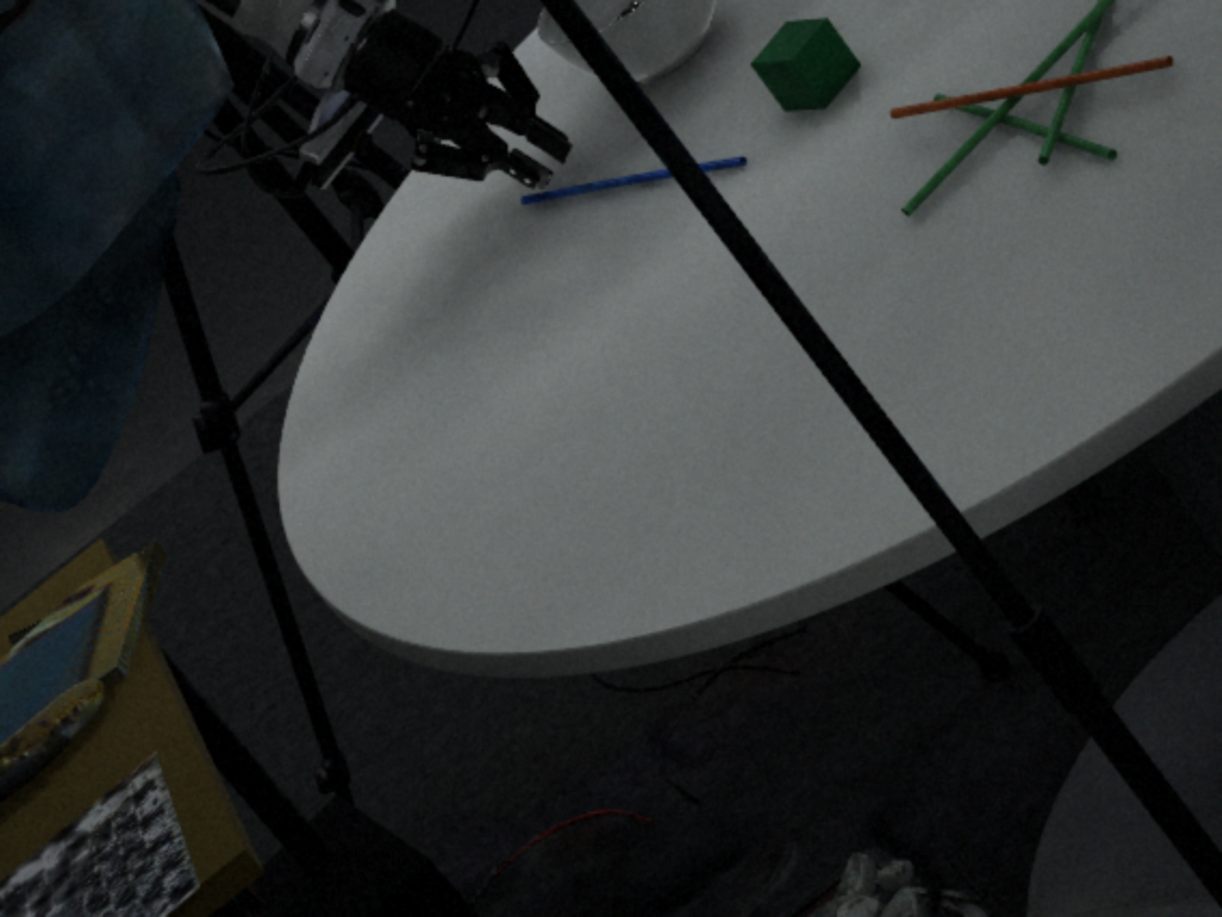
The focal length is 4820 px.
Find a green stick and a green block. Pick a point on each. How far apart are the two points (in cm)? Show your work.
Green stick: pixel (949, 164), depth ~ 339.0 cm
Green block: pixel (805, 69), depth ~ 359.8 cm
Gap across the image ~ 11.6 cm
Depth gap = 359.8 - 339.0 = 20.8 cm
Straight-line distance = sqrt(gap across the image**2 + depth gap**2) = sqrt(11.6**2 + 20.8**2) = 23.8 cm
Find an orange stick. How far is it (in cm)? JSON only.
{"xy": [893, 113], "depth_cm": 347.1}
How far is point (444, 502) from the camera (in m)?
3.501
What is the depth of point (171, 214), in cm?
267.4
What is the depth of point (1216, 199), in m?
3.149
